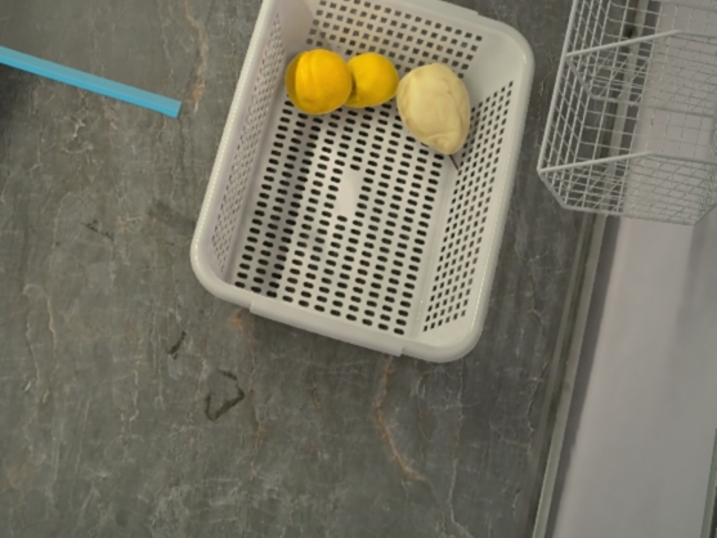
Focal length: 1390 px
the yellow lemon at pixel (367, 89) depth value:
1.4 m
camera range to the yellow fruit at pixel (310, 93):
1.3 m
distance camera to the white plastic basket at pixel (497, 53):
1.4 m
